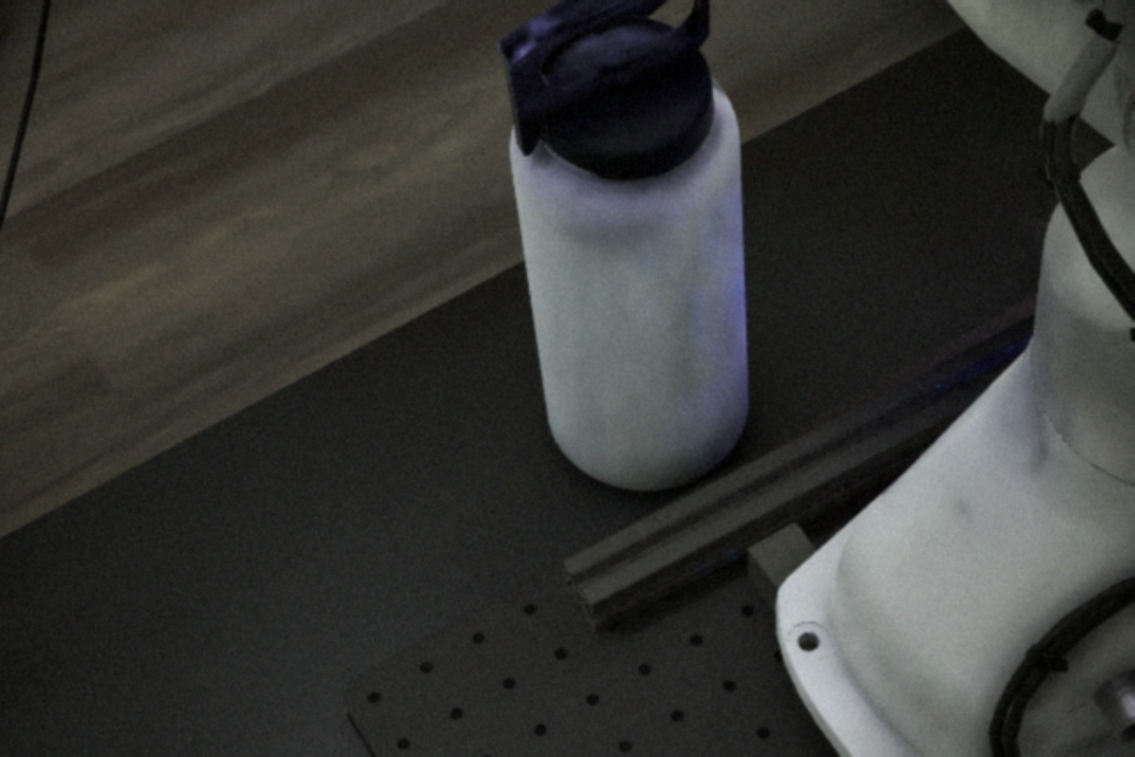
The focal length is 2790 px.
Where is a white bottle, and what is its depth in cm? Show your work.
Position in the image: (634, 370)
Opposite edges: (532, 305), (744, 275)
Size in pixels = sqrt((744 - 532)^2 + (305 - 275)^2) = 214 px
Physical size ≈ 8.7 cm
Distance from the camera = focal length * physical size / size in pixels = 2790 * 8.7 / 214 = 113.4 cm
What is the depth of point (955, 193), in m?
1.290
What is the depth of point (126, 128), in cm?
233.7
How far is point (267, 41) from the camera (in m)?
2.374
